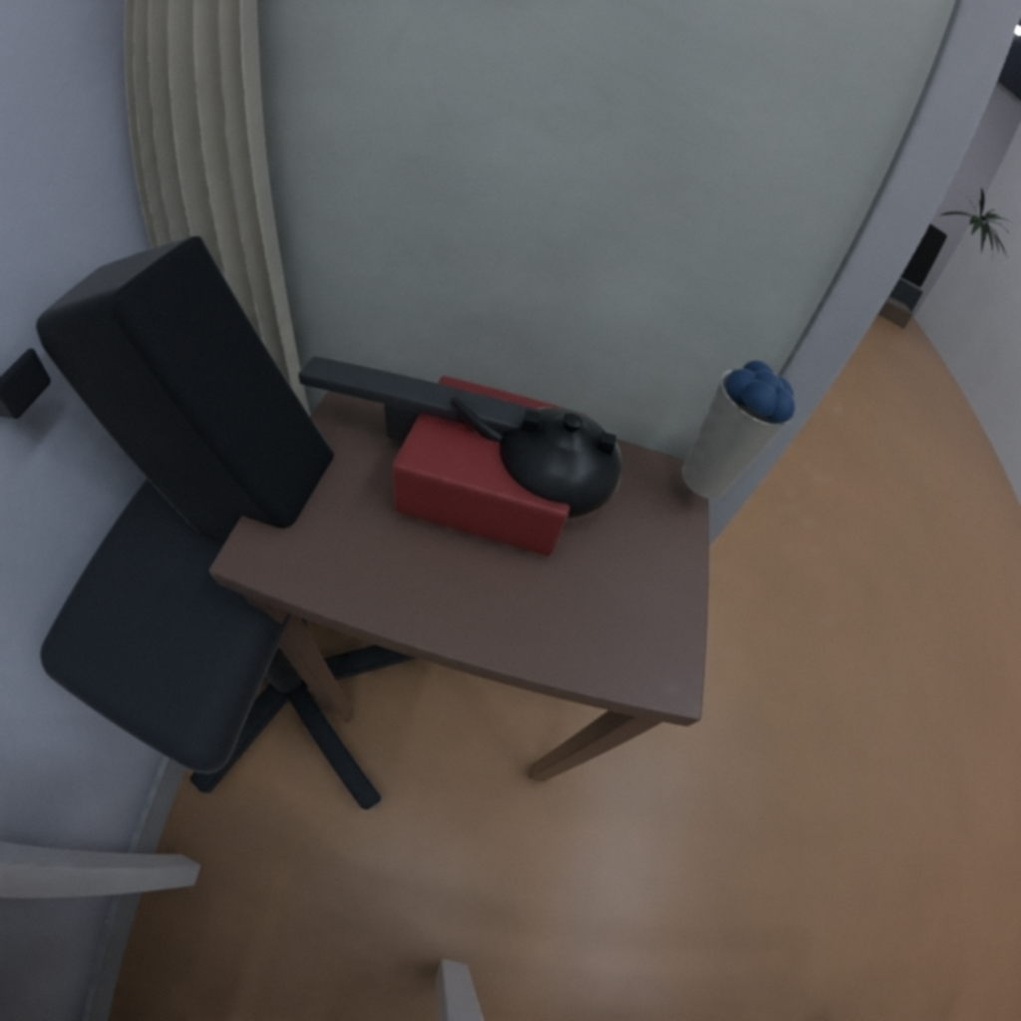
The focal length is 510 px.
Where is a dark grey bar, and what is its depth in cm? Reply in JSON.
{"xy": [371, 381], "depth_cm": 41.2}
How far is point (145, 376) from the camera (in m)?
0.284
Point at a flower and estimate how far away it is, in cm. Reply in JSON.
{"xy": [768, 397], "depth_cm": 34.1}
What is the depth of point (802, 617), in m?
1.105
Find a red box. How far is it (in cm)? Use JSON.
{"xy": [445, 489], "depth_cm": 38.4}
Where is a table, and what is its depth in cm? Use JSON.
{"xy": [644, 632], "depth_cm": 39.6}
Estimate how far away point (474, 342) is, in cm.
49.8
